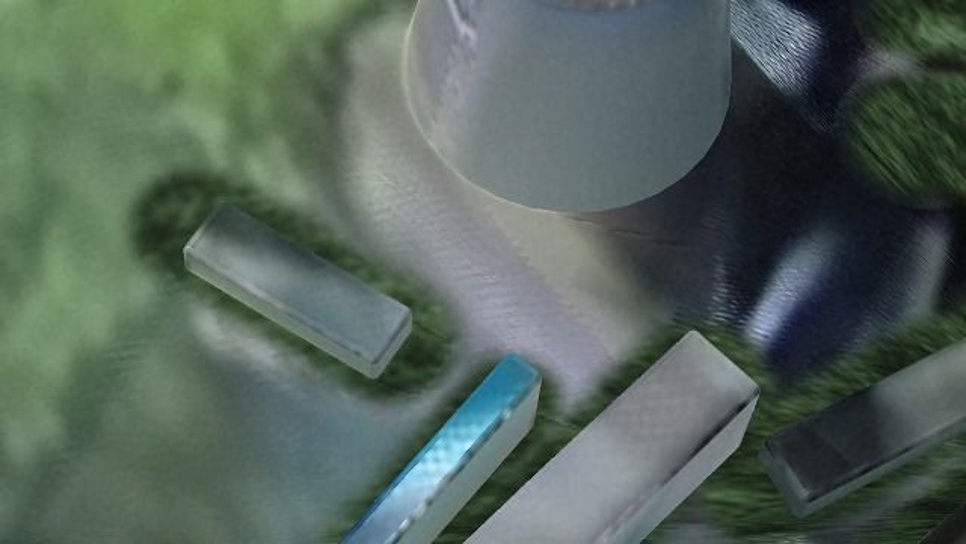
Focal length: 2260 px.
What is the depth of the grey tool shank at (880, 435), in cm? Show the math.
Actual span ≈ 1.4 cm
Endpoints: (858, 391), (897, 468)
Span in the image = √((897 − 858)² + (468 − 391)²) = 86 px
Depth = focal length × actual span ÷ span in the image = 2260 × 1.4 ÷ 86 = 36.8 cm
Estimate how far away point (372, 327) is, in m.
0.372
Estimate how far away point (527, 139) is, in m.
0.378
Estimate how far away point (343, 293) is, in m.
0.375
